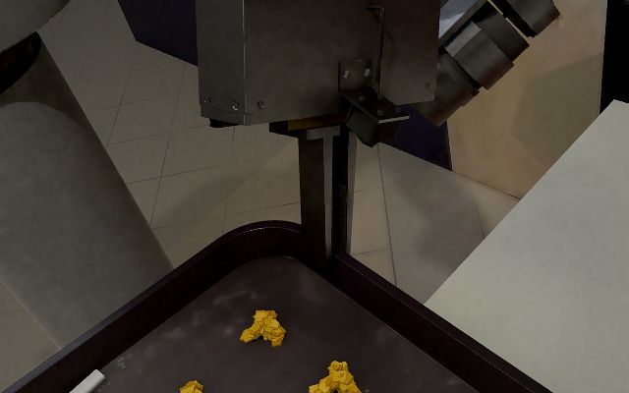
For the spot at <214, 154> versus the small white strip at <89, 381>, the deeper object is the spot at <214, 154>.
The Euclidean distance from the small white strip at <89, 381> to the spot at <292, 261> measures 15.1 cm.
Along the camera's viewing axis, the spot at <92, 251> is 67.6 cm out.
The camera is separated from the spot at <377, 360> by 41.2 cm.
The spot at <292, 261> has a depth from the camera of 48.2 cm.
